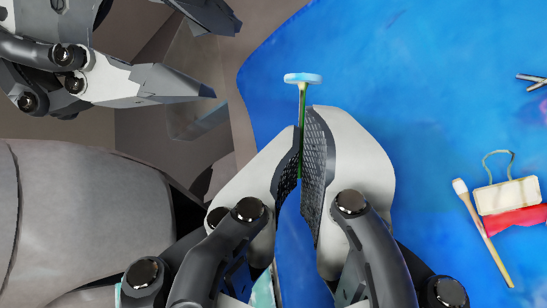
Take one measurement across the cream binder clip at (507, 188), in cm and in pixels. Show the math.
Real size ≈ 3.1 cm
Opposite edges: (496, 149), (518, 225)
Size in pixels = √((518 − 496)² + (225 − 149)²) = 79 px
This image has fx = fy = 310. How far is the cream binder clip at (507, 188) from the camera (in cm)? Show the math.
Distance = focal length × real size / size in pixels = 310 × 3.1 / 79 = 12.2 cm
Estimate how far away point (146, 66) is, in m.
0.12
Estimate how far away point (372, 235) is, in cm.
7.4
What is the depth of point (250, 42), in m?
0.25
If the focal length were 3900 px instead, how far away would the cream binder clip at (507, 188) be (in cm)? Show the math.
Distance = focal length × real size / size in pixels = 3900 × 3.1 / 79 = 153.0 cm
